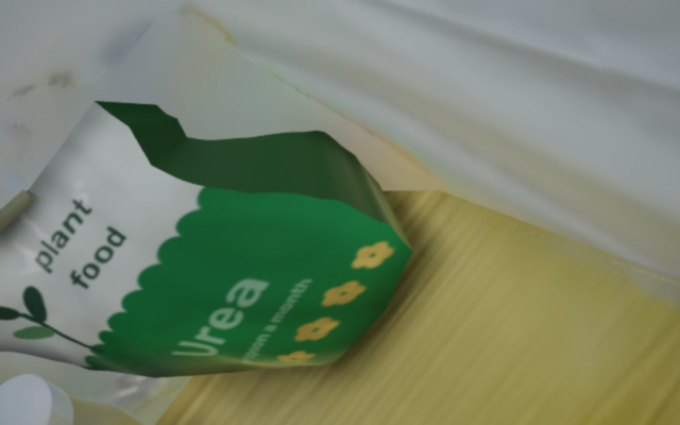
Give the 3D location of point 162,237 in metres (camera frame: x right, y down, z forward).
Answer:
(-0.072, 0.010, 0.642)

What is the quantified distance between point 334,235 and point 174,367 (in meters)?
0.089

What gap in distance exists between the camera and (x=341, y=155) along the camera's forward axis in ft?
2.443

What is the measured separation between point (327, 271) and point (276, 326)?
3.4 cm

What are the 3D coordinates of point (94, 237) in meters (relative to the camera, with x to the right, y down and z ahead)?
(-0.099, 0.010, 0.635)

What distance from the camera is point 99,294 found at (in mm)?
634

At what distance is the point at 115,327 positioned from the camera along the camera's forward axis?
0.640 m

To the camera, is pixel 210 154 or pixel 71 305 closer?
pixel 71 305

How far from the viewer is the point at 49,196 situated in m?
0.635

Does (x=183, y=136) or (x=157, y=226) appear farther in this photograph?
(x=183, y=136)

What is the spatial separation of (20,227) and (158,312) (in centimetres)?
6.5

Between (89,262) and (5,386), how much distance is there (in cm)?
8.0

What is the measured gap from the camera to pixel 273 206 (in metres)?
0.669

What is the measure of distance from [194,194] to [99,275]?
0.052m

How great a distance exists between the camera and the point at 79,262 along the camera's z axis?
2.077ft

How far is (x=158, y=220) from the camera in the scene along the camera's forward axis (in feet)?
2.102

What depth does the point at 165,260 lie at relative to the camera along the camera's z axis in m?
0.642

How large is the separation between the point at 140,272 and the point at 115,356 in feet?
0.134

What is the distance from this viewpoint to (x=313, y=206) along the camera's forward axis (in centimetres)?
68.1

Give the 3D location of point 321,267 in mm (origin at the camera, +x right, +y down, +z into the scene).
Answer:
(-8, 24, 682)
